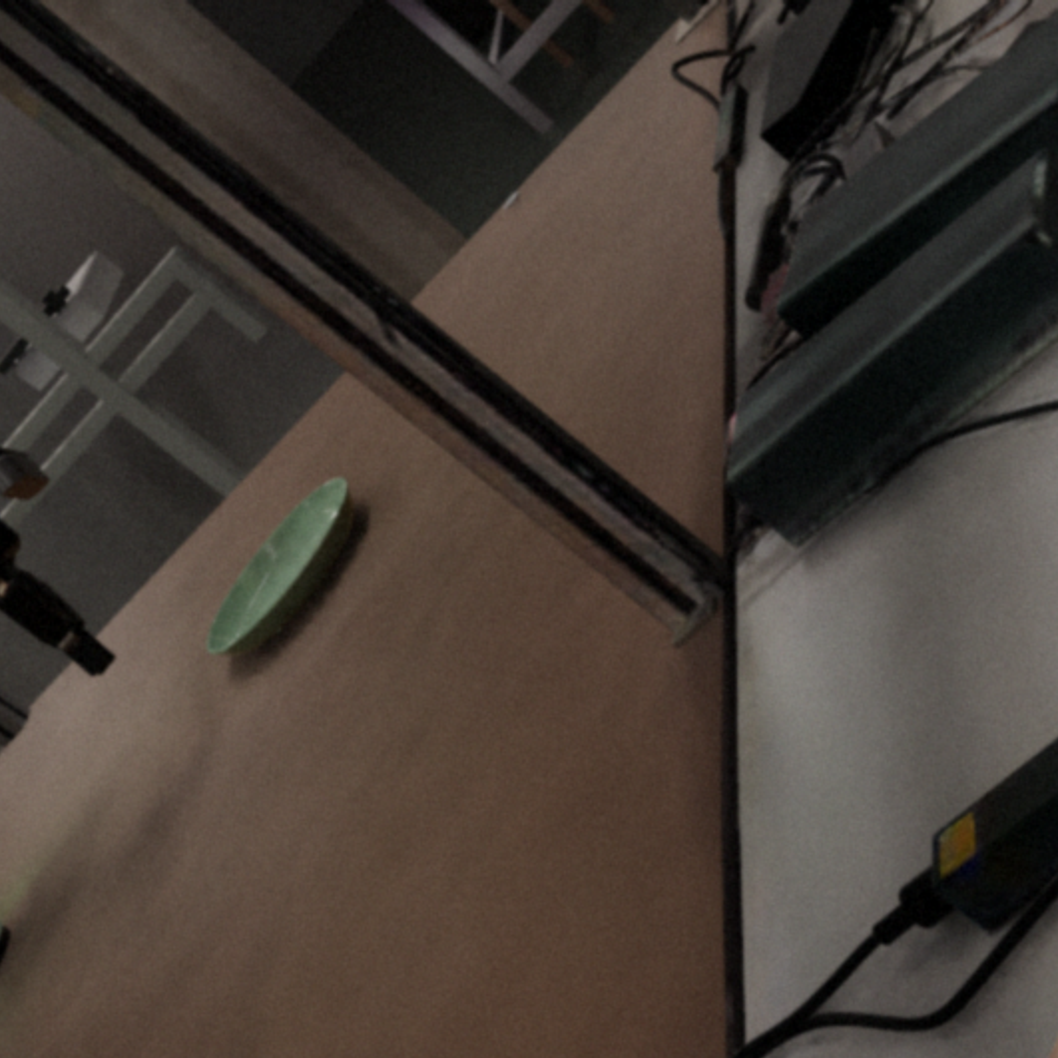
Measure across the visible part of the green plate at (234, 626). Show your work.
Real size: about 18.0 cm
Edge pixels: (225, 653), (348, 488)
Size in pixels = sqrt((348 - 225)^2 + (653 - 488)^2) = 206 px
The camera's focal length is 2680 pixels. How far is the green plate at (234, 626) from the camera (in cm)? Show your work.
Distance from the camera = focal length * real size / size in pixels = 2680 * 18.0 / 206 = 234.2 cm
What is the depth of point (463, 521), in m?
2.094
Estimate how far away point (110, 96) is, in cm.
142.9
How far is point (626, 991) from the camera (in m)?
1.323
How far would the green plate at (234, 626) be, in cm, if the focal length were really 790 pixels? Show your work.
Distance from the camera = focal length * real size / size in pixels = 790 * 18.0 / 206 = 69.0 cm
